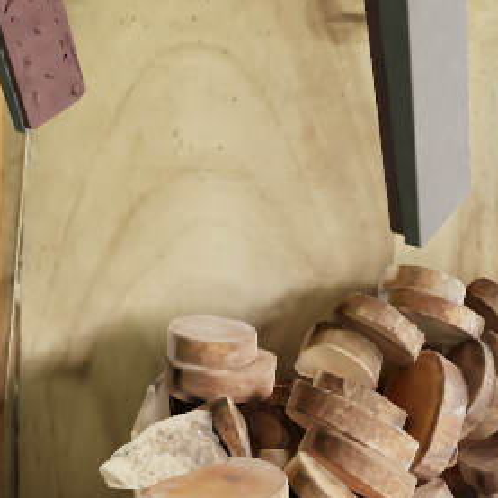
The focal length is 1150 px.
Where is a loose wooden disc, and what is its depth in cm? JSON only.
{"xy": [358, 425], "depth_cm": 68.7}
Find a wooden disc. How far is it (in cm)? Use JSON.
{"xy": [220, 344], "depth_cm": 75.0}
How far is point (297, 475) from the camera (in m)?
0.666
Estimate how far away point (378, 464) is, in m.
0.681
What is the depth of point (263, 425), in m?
0.799
